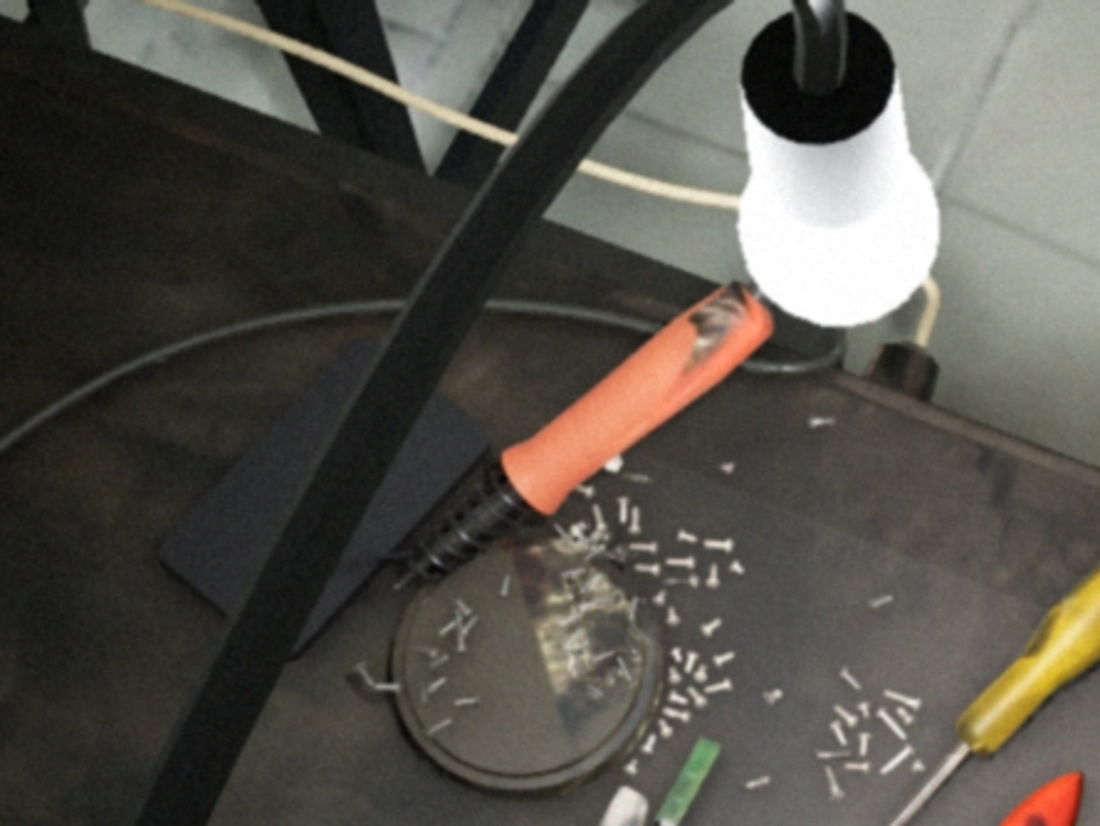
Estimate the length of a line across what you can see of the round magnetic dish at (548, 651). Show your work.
Physical size ≈ 10.5 cm
Opposite edges: (422, 753), (632, 585)
Size in pixels = √((632 - 422)² + (753 - 585)²) = 269 px
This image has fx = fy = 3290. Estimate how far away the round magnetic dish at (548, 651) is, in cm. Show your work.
Depth = focal length × physical size / size in pixels = 3290 × 10.5 / 269 = 128.4 cm
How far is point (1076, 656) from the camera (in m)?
1.279
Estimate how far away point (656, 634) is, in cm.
129.8
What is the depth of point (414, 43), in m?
2.212
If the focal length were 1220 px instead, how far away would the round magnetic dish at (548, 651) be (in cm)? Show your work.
Depth = focal length × physical size / size in pixels = 1220 × 10.5 / 269 = 47.6 cm
